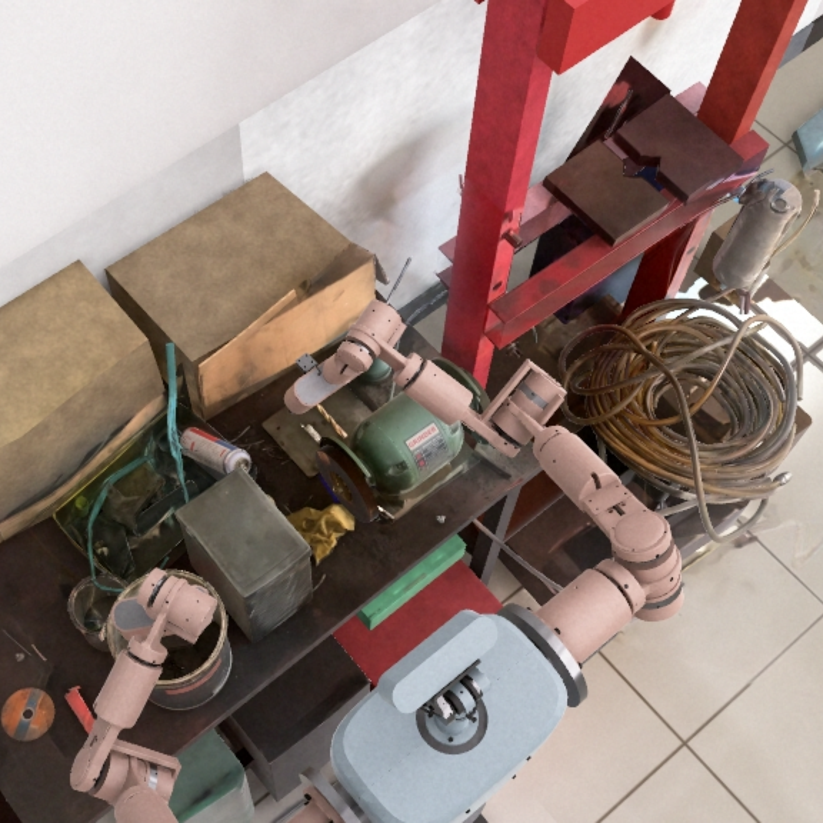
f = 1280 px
Query: How wide is the coiled hose?
Result: 0.51m
Query: the green bench grinder vs the grey metal cylinder @ (740, 267), which is further away
Result: the grey metal cylinder
Query: Would you say the dark brown metal block @ (697, 159) is wider than 0.28m?
Result: nope
Query: Tell me if the grey metal cylinder @ (740, 267) is wider than 0.18m.
Result: nope
Query: Which of these is closer to the viewer: the coiled hose or the cardboard box @ (75, 387)?
Result: the cardboard box
Query: What distance separates the dark brown metal block @ (697, 159) from the camera?
Result: 2.63m
